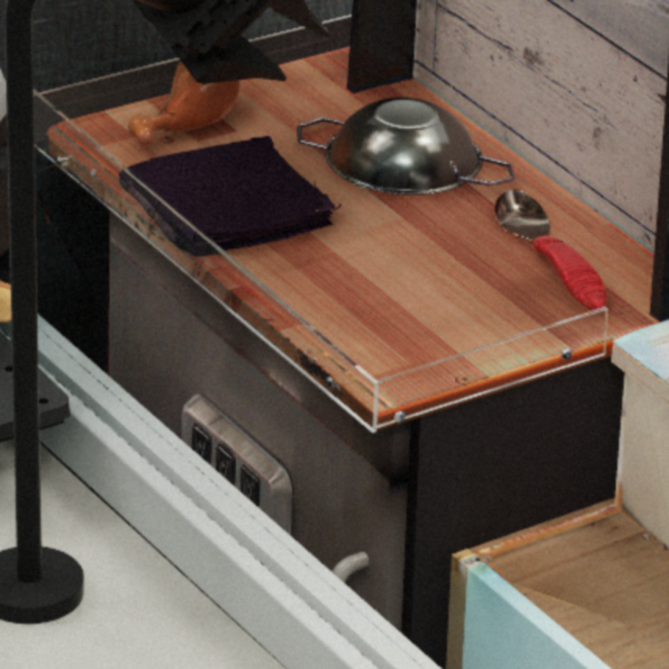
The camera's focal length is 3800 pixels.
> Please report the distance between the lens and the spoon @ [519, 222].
~2.38 metres
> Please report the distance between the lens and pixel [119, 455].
~2.15 metres
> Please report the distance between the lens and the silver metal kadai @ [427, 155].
~2.41 metres
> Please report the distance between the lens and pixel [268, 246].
~2.35 metres
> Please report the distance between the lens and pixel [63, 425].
~2.20 metres
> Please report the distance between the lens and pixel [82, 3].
~2.53 metres
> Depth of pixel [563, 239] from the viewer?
~2.36 metres
